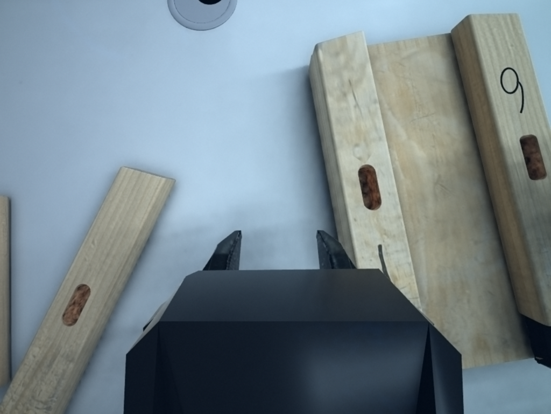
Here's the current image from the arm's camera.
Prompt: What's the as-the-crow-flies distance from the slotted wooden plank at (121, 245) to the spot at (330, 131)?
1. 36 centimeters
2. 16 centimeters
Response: 2. 16 centimeters

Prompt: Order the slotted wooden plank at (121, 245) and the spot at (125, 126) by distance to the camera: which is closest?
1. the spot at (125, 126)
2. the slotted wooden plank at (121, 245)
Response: 2. the slotted wooden plank at (121, 245)

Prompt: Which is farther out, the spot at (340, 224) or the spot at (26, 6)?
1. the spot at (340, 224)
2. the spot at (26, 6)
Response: 2. the spot at (26, 6)

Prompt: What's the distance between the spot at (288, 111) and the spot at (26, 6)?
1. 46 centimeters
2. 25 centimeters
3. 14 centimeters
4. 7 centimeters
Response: 2. 25 centimeters

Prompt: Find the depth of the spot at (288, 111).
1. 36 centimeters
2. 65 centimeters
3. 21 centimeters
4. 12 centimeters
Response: 3. 21 centimeters

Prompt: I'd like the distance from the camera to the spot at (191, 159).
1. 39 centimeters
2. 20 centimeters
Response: 2. 20 centimeters

